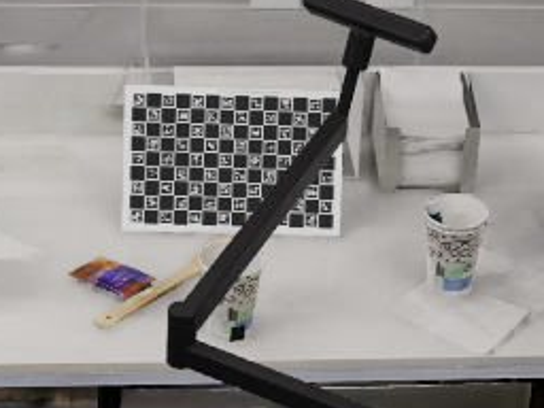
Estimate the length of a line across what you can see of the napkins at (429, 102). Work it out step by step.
Actual span ≈ 12.2 cm
Endpoints: (386, 102), (469, 102)
Apparent span = 469 - 386 = 83 px
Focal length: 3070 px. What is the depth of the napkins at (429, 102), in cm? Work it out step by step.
Distance = focal length × actual span / apparent span = 3070 × 12.2 / 83 = 451.3 cm
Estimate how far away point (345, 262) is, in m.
4.291
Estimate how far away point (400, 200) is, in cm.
444.1
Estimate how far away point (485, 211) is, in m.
4.196
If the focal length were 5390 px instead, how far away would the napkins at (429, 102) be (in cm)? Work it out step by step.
Distance = focal length × actual span / apparent span = 5390 × 12.2 / 83 = 792.3 cm
